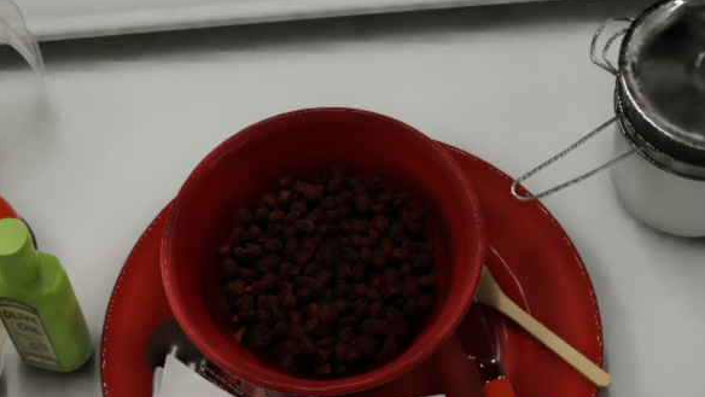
I need the actual distance from the green bottle at x=36, y=320 to the metal utensil at x=635, y=135, not the on-screen one. Tell me briefly.
Looks like 316 millimetres.
Guess how far the green bottle at x=36, y=320 is from the lens. Tell me briefly.
766 millimetres or so.
Distance of the metal utensil at x=635, y=135 from the lens? Tell me briefly.
Close to 798 millimetres.
please estimate depth for pixel x=382, y=202
Tell me briefly.
821 millimetres, roughly.
Tell me the distance between the camera and pixel x=326, y=180. Tell me briefly.
About 847 millimetres from the camera.
Range to pixel x=587, y=3? Tell me briefly.
I'd say 934 millimetres.
Tell me the distance between the camera and pixel x=454, y=59. Tell me briefly.
916 millimetres, roughly.
Less than 500 millimetres from the camera: is that where pixel x=153, y=344 is? Yes or no?
no
